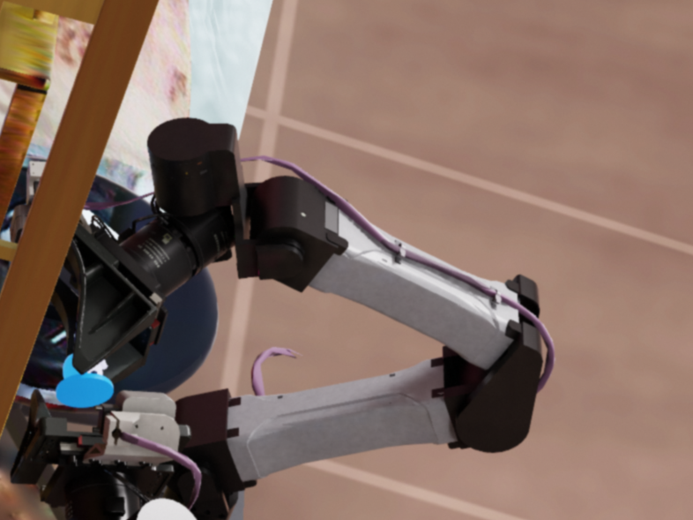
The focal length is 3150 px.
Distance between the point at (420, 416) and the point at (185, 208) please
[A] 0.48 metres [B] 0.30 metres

[B] 0.30 metres

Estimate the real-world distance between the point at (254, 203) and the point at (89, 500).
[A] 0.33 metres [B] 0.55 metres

[A] 0.33 metres

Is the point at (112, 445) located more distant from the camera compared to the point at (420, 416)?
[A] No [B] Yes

[A] No

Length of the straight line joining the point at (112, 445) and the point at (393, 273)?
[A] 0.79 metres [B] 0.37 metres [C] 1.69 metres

[B] 0.37 metres

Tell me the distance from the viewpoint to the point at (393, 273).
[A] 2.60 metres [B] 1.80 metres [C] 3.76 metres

[A] 2.60 metres

